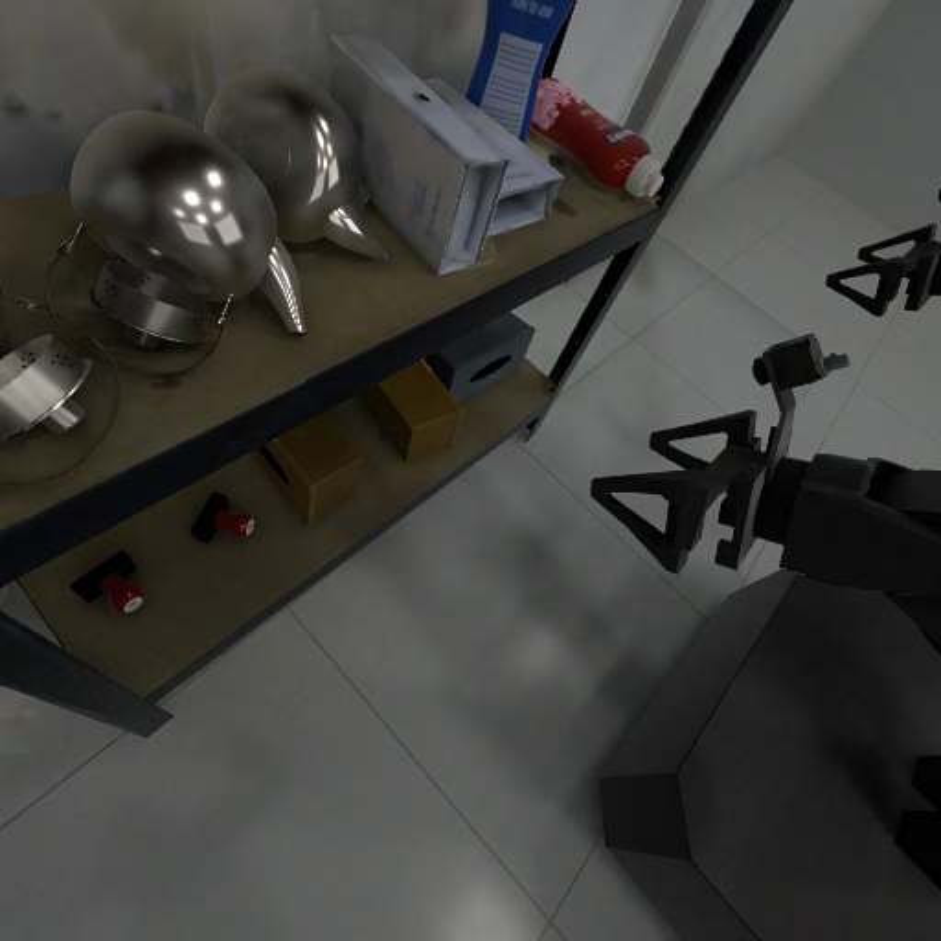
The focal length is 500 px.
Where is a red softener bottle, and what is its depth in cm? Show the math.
Pixel: (568, 127)
Edge pixels: (569, 154), (599, 112)
Size in pixels = sqrt((599 - 569)^2 + (154 - 112)^2) = 52 px
Actual size: about 6.9 cm
Depth = focal length * actual size / size in pixels = 500 * 6.9 / 52 = 66.3 cm
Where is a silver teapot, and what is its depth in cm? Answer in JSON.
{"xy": [160, 225], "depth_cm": 31.0}
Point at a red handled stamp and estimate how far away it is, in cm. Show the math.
Pixel: (118, 568)
Edge pixels: (97, 566), (128, 612)
Size in pixels = sqrt((128 - 97)^2 + (612 - 566)^2) = 55 px
Actual size: about 7.2 cm
Depth = focal length * actual size / size in pixels = 500 * 7.2 / 55 = 65.5 cm
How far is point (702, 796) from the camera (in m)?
0.623
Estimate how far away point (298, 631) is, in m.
0.826
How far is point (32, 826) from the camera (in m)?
0.626
